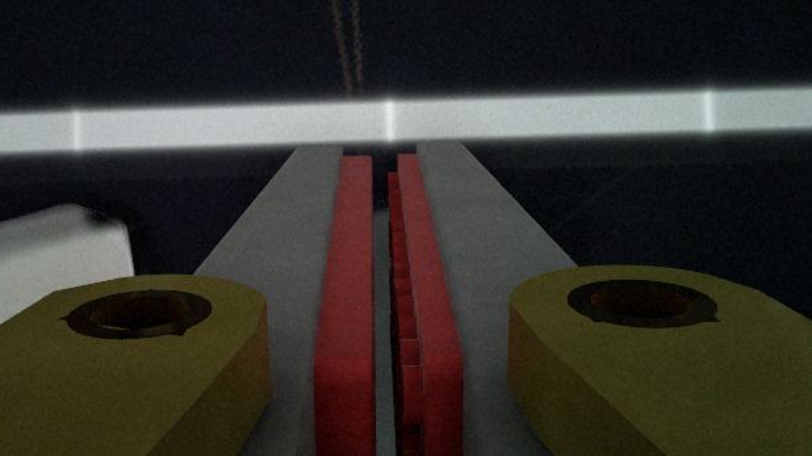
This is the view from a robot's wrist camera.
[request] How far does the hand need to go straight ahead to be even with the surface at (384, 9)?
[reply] ~0.027 m
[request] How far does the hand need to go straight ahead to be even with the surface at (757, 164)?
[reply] ~0.019 m
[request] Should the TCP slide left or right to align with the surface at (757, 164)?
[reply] right
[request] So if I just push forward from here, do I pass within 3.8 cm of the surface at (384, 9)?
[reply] yep
